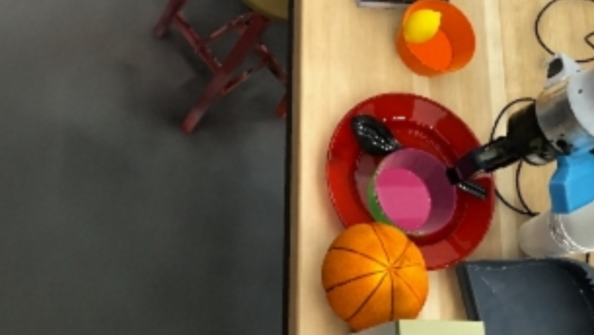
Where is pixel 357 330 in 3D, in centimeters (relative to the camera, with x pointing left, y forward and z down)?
(-7.6, 102.7, 20.6)

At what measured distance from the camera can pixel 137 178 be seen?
2.026 m

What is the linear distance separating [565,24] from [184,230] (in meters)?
1.072

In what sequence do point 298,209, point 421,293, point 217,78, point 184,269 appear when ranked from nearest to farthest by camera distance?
point 421,293 < point 298,209 < point 217,78 < point 184,269

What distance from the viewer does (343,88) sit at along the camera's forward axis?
116.9 cm

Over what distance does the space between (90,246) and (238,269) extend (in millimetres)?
377

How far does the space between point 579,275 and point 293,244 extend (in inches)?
16.55

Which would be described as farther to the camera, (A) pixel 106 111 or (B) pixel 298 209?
(A) pixel 106 111

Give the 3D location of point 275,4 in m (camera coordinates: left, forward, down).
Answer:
(0.043, 1.572, -0.320)

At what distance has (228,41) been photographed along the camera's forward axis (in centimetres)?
223.7

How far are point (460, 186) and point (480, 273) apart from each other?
0.126 metres

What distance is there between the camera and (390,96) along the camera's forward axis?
1160 millimetres

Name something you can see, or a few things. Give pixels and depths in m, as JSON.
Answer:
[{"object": "orange ball", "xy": [371, 283], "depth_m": 0.974}, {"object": "orange bowl", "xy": [448, 59], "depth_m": 1.243}, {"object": "pink bowl", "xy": [421, 209], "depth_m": 1.134}]

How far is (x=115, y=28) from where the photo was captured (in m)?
2.135

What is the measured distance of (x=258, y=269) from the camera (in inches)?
81.02

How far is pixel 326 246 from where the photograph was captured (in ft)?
3.563

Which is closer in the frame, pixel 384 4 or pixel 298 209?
pixel 298 209

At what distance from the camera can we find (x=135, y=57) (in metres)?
2.128
